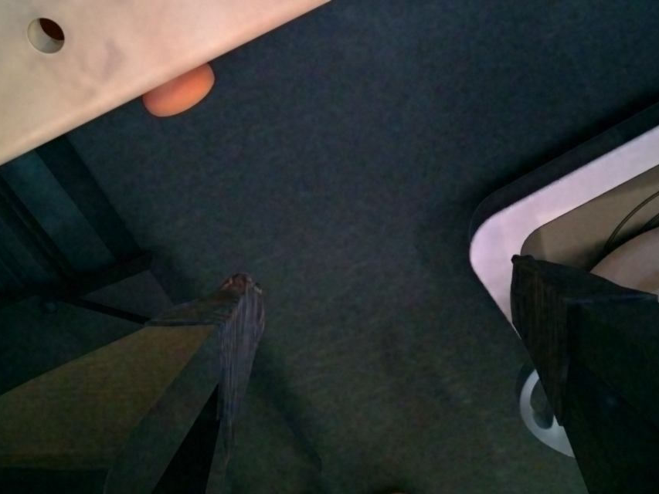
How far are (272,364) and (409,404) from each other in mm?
72

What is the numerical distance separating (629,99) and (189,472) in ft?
0.855

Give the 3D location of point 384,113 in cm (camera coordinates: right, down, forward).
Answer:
(2.2, -5.3, 32.7)

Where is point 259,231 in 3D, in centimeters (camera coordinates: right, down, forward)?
(-3.0, -0.6, 35.7)

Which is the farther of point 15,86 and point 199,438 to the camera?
point 15,86

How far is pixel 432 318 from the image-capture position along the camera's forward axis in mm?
381

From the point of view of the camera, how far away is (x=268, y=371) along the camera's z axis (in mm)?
399

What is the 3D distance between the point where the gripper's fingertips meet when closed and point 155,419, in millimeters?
68

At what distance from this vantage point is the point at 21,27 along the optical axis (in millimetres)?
196

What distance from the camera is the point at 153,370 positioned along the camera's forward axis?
104 millimetres

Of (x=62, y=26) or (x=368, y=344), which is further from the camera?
(x=368, y=344)

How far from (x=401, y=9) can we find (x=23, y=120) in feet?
0.495

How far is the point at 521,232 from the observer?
316mm

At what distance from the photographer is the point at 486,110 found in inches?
12.81

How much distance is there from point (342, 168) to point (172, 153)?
6.9 cm

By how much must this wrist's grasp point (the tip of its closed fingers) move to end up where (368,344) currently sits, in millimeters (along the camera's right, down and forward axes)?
(8, 39, 237)

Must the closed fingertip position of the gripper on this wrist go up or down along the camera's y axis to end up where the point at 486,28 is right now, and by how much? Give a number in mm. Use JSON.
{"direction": "up", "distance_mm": 89}

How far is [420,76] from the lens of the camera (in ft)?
1.043

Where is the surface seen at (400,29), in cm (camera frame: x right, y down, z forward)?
(2.7, -8.1, 30.8)

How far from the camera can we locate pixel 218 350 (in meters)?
0.125

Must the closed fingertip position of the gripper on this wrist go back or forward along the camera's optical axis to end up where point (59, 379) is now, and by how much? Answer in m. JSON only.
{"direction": "back", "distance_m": 0.052}

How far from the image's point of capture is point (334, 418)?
0.416 metres

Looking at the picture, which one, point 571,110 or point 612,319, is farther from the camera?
point 571,110

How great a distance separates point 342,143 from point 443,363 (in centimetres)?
12.7

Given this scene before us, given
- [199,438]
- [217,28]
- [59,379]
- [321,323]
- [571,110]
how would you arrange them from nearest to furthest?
[59,379] → [199,438] → [217,28] → [571,110] → [321,323]

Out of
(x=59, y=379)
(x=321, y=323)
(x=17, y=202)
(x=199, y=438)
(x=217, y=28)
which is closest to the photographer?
(x=59, y=379)

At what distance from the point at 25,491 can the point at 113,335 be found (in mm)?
280
